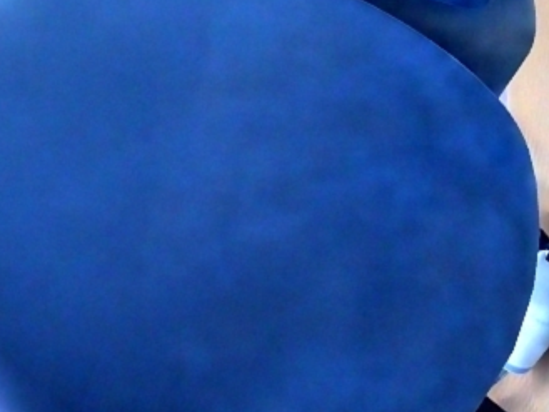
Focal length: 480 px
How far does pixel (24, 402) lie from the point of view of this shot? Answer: 3.1 centimeters
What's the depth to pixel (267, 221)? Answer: 2.7 centimeters
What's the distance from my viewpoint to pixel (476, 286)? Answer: 3.4 centimeters
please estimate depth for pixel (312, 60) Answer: 2.9 centimeters
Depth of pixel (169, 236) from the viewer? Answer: 2.7 centimeters
